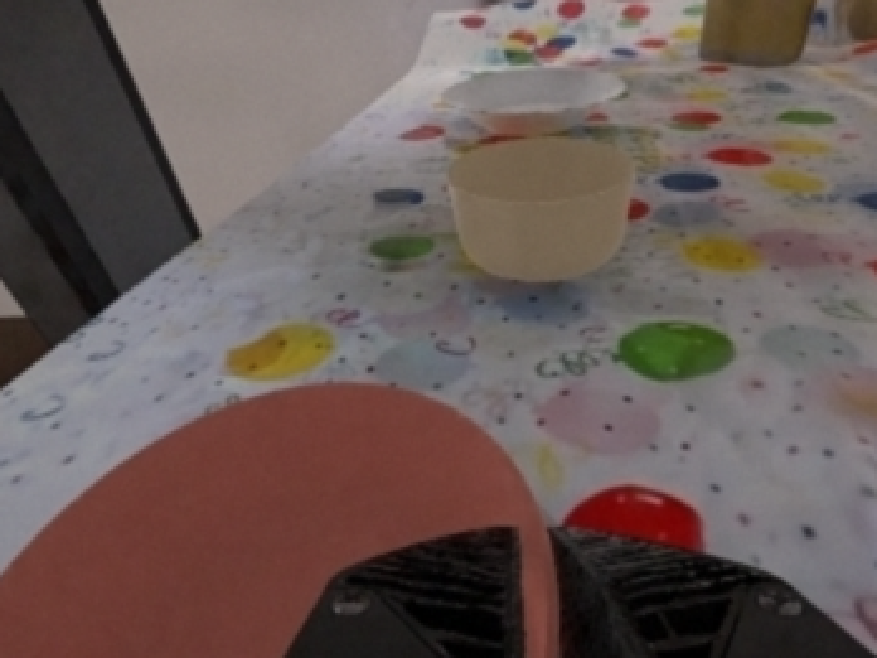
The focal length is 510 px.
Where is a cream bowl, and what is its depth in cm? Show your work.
Pixel: (558, 233)
Edge pixels: (454, 209), (626, 209)
Apparent span = 626 - 454 = 172 px
True span ≈ 9.4 cm
Distance = focal length · true span / apparent span = 510 · 9.4 / 172 = 27.9 cm
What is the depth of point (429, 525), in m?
0.153
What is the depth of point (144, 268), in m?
0.488
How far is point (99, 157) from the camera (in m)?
0.438
